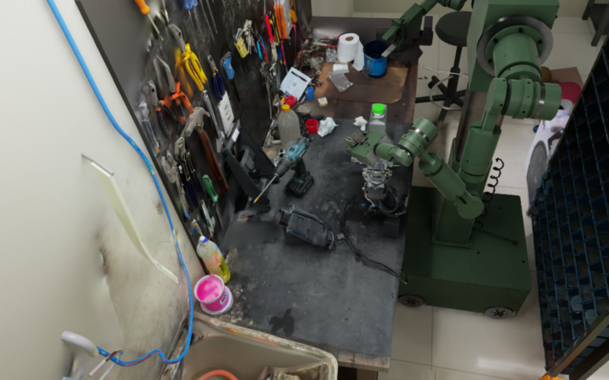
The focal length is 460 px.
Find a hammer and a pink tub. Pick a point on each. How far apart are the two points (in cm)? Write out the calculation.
Hammer: pixel (197, 118), depth ≈ 125.7 cm
Pink tub: pixel (207, 289), depth ≈ 142.4 cm
Gap in the image plane ≈ 50.1 cm
Depth gap = 142.4 − 125.7 = 16.7 cm
Straight-line distance = √(gap in the image plane² + depth gap²) = √(50.1² + 16.7²) = 52.8 cm
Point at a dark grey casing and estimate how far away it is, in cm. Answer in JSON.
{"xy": [298, 228], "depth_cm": 145.7}
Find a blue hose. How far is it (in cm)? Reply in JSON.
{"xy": [113, 121], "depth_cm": 94.5}
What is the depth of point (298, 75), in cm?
207.1
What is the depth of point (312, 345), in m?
1.344
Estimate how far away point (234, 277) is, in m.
1.509
